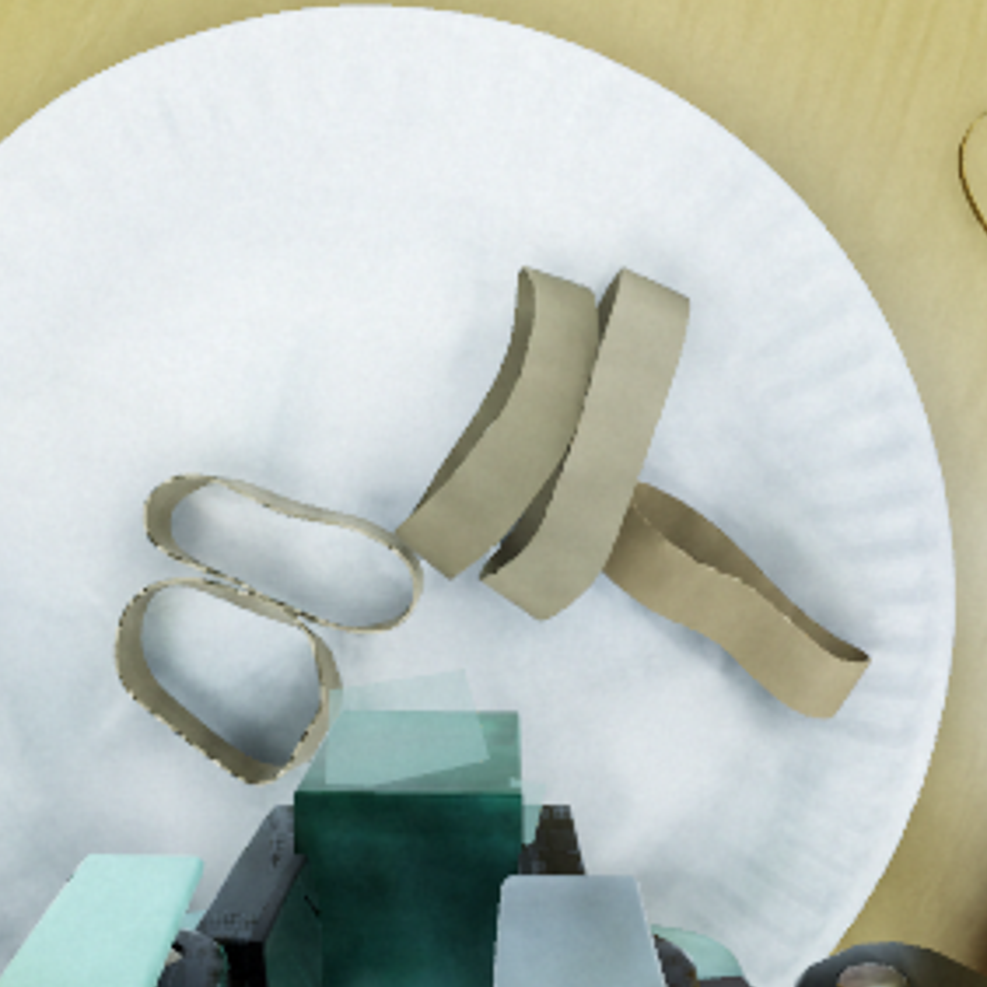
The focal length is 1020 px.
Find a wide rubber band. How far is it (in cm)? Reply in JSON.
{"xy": [533, 372], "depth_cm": 16.3}
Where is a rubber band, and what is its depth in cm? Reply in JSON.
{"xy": [187, 722], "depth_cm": 18.6}
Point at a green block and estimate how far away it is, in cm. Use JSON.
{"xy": [411, 761], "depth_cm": 10.3}
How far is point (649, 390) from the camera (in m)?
0.166
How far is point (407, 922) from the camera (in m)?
0.102
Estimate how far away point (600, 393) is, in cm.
16.5
